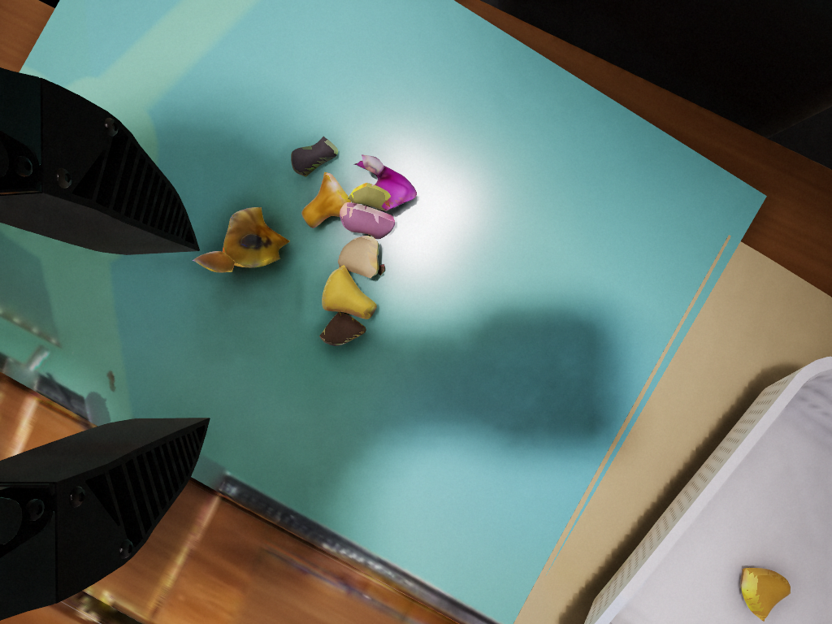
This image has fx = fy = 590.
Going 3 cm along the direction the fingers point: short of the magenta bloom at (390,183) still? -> yes
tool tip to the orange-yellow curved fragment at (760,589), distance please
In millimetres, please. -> 225 mm
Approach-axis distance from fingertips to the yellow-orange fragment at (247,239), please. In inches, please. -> 2.0 in
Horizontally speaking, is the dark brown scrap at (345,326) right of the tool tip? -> yes
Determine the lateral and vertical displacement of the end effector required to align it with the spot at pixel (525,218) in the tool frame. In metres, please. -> right 0.109 m, then up 0.045 m
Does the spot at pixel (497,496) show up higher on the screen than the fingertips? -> no
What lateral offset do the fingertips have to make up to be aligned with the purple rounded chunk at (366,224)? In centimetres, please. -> right 4.9 cm
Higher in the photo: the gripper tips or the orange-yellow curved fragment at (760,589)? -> the gripper tips
